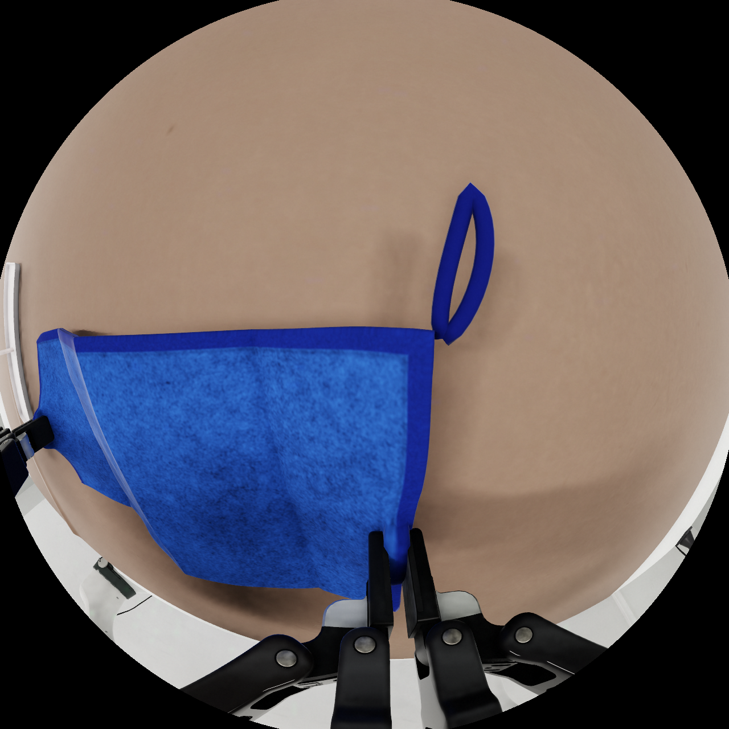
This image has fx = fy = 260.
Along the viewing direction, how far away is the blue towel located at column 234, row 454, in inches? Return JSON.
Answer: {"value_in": 3.7}
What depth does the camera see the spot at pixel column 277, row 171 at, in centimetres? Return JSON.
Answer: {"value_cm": 7.8}
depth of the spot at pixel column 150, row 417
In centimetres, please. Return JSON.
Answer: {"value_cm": 7.7}
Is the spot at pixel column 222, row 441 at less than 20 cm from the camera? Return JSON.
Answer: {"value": true}
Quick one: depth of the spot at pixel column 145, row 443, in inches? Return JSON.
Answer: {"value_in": 3.1}
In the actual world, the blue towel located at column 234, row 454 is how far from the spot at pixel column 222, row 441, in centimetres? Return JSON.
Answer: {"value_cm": 0.8}
